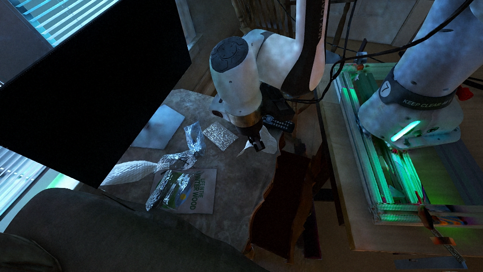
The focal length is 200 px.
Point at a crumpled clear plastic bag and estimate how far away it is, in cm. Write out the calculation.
Location: (172, 176)
Edge pixels: (150, 211), (175, 171)
Span in the image = √((175 − 150)² + (211 − 171)²) = 47 px
Physical span ≈ 14.4 cm
Depth = focal length × physical span / span in the image = 200 × 14.4 / 47 = 61.3 cm
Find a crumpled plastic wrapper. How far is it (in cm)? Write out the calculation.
Location: (195, 132)
Edge pixels: (187, 142), (204, 137)
Span in the image = √((204 − 187)² + (142 − 137)²) = 18 px
Physical span ≈ 7.4 cm
Depth = focal length × physical span / span in the image = 200 × 7.4 / 18 = 82.2 cm
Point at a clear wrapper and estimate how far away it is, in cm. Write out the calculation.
Location: (179, 192)
Edge pixels: (167, 207), (193, 171)
Span in the image = √((193 − 167)² + (207 − 171)²) = 44 px
Physical span ≈ 14.5 cm
Depth = focal length × physical span / span in the image = 200 × 14.5 / 44 = 65.9 cm
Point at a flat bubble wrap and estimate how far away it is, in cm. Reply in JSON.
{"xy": [222, 137], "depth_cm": 77.9}
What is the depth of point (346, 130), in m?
0.584
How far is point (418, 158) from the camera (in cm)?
52.0
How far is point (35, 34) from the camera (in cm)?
58.0
